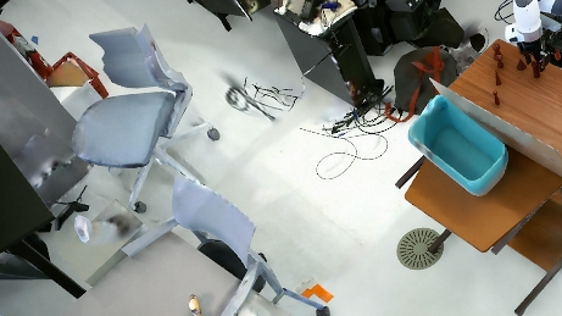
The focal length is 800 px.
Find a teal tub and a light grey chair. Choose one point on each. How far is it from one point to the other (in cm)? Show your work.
Teal tub: at (438, 122), depth ≈ 321.2 cm
Light grey chair: at (157, 118), depth ≈ 395.9 cm
Offset in the image plane ≈ 133.2 cm
Depth offset = 395.9 − 321.2 = 74.7 cm
Straight-line distance = √(offset in the image plane² + depth offset²) = √(133.2² + 74.7²) = 152.7 cm
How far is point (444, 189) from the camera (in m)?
3.084
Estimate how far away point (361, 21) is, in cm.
413.3
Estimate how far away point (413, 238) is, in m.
3.726
